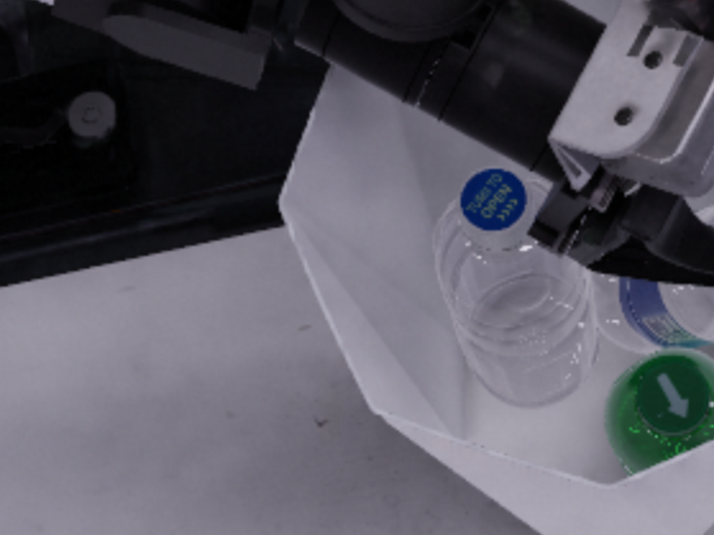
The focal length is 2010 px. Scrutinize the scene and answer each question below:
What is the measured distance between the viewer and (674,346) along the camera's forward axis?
88.1 centimetres

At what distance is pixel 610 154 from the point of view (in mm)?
596

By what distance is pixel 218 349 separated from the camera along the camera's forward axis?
1022mm

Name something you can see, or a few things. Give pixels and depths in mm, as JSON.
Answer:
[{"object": "clear plastic bottle", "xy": [500, 298], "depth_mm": 828}]

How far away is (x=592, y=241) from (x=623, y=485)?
8.5 cm

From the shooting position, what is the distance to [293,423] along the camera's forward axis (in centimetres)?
100.3

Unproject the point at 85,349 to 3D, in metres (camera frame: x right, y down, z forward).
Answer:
(-0.139, 0.042, 1.034)

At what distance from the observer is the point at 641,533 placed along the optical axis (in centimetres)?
88.0

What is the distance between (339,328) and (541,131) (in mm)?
103

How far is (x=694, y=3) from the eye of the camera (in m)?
0.60

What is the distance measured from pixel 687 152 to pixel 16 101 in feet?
1.79

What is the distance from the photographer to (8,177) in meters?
1.04

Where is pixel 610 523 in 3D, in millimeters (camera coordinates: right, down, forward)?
(103, 104, 816)

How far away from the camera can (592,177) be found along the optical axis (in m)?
0.65
